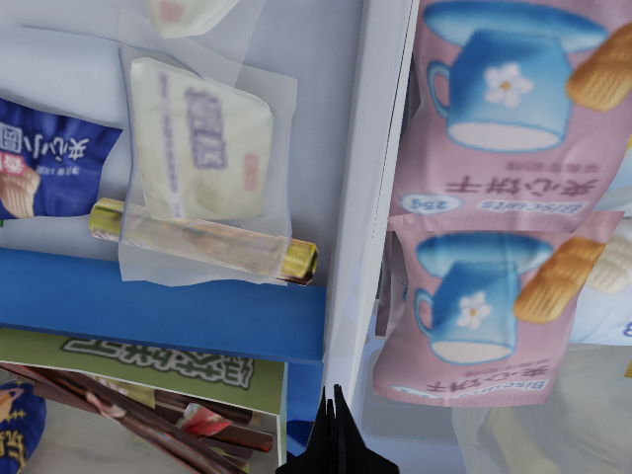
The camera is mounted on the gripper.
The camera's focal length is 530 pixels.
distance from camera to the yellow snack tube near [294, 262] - 30.3 centimetres
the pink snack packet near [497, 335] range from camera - 20.9 centimetres
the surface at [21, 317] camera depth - 29.6 centimetres
